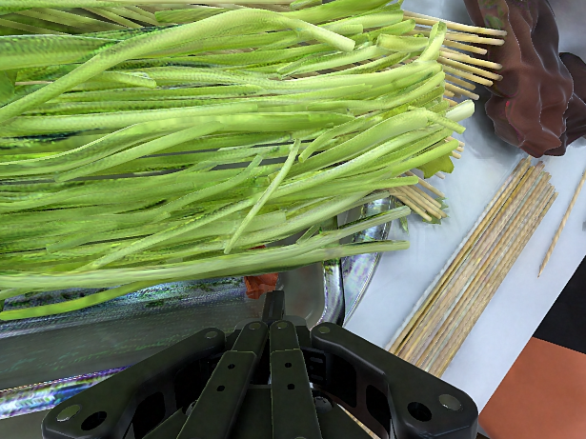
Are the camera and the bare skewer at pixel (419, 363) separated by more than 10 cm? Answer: Yep.
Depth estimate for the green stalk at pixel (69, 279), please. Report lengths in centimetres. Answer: 9.9 cm.
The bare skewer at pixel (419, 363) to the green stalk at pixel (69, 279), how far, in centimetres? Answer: 22.8 cm.
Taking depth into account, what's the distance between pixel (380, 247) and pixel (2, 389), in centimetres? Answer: 21.1 cm.
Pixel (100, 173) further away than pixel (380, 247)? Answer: Nope.
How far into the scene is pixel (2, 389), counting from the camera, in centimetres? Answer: 11.3 cm.
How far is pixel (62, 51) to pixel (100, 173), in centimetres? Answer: 4.9 cm.
